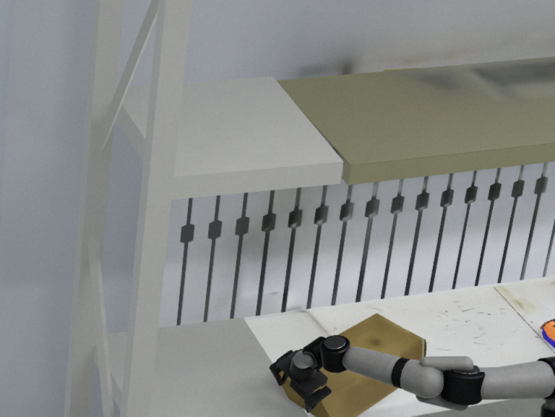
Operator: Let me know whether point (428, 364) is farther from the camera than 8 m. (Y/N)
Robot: N
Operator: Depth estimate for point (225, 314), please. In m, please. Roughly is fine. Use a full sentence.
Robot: Looking through the camera, point (225, 314) is about 4.3 m away.
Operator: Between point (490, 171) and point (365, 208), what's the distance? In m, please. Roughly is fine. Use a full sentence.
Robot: The 3D distance between point (490, 171) and point (365, 208) comes to 0.4 m.
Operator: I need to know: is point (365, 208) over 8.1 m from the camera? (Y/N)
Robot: N
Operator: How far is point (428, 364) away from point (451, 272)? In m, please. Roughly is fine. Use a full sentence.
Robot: Going straight from point (428, 364) to point (451, 272) covers 0.9 m.
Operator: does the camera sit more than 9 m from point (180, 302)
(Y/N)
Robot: N
